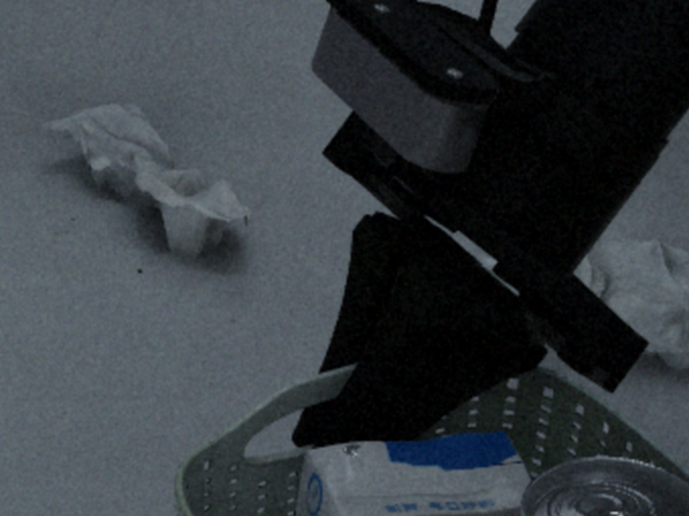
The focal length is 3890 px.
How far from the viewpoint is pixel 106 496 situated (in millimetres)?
1345

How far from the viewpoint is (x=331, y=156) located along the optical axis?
4.021ft

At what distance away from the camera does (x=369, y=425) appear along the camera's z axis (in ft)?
3.869

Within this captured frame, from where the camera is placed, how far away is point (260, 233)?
4.932 feet

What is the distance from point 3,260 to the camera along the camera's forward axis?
1463mm

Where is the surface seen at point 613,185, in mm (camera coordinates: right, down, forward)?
(80, -22, 1161)

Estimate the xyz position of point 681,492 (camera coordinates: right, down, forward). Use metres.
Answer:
(0.093, 0.065, 1.066)

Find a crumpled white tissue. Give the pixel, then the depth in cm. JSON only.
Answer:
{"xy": [669, 308], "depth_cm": 147.1}

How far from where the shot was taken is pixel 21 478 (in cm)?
134.8

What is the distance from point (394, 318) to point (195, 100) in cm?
43.3

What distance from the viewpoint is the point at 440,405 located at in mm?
1185

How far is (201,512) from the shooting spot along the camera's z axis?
1.162 m
